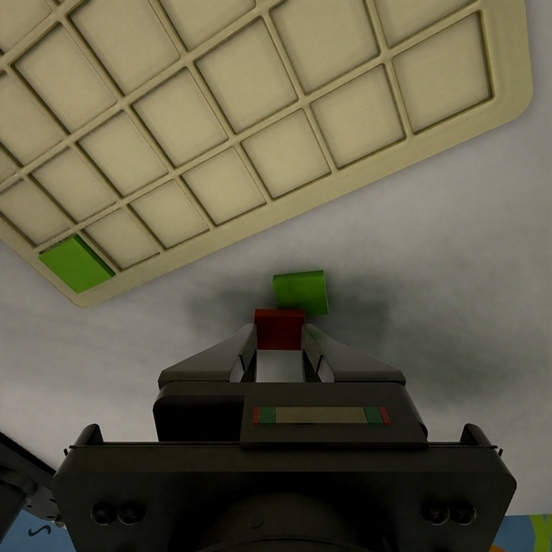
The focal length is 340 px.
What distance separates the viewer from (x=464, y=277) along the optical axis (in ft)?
0.532

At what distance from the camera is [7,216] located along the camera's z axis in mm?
155

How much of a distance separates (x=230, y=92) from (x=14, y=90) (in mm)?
79

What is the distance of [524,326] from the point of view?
0.582ft

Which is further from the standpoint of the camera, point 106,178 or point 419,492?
point 106,178

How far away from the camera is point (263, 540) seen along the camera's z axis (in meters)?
0.064

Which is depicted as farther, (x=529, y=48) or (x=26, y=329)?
(x=26, y=329)

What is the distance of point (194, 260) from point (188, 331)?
0.058 meters

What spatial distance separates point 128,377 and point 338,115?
20.7cm

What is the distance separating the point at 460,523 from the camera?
0.076m

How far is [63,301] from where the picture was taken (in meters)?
0.191

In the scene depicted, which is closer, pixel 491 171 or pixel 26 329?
pixel 491 171

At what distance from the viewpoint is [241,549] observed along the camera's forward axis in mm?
63

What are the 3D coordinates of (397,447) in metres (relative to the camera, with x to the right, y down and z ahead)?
(0.028, 0.039, 0.077)

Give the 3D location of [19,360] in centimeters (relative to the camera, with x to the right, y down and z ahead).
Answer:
(-17.3, 5.7, 22.8)

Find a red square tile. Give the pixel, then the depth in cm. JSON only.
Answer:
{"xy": [283, 329], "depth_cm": 17.1}

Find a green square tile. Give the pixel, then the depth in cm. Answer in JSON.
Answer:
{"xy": [78, 253], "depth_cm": 15.8}

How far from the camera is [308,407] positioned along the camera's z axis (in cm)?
8.5
